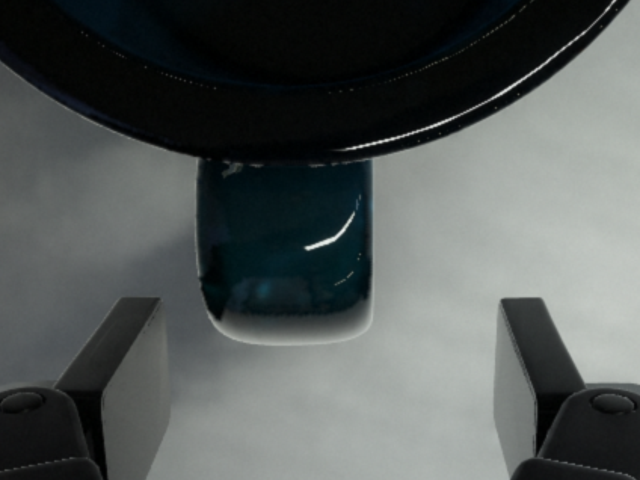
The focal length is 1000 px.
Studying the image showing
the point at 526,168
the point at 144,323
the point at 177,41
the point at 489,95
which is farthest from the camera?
the point at 526,168

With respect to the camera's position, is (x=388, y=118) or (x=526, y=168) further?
(x=526, y=168)

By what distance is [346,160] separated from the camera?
0.123 metres

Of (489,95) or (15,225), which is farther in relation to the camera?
(15,225)

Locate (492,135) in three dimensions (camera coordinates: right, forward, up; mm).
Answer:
(37, 211, 22)

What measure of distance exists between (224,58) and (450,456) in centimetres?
10.0

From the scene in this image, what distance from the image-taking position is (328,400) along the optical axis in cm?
22.1

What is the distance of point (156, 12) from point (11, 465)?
0.116 metres

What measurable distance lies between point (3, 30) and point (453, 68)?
54 millimetres

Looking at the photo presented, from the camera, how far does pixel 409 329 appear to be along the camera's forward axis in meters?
0.218

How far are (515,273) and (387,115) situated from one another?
4.05 inches

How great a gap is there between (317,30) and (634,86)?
2.70 inches

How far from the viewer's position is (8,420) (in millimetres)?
111

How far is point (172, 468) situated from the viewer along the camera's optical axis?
22.5cm

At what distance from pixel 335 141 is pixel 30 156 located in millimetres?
115

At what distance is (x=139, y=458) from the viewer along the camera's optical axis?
0.142 m

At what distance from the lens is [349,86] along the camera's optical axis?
0.121 metres

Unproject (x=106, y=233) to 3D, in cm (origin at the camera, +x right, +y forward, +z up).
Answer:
(-4.6, 21.9, 0.1)

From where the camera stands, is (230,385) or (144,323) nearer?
(144,323)

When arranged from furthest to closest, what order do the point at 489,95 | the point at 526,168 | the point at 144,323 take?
the point at 526,168 → the point at 144,323 → the point at 489,95

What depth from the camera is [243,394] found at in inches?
8.73

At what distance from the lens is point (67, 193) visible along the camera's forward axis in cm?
21.8

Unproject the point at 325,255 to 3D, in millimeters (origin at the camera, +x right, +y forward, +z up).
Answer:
(1, 134, -2)
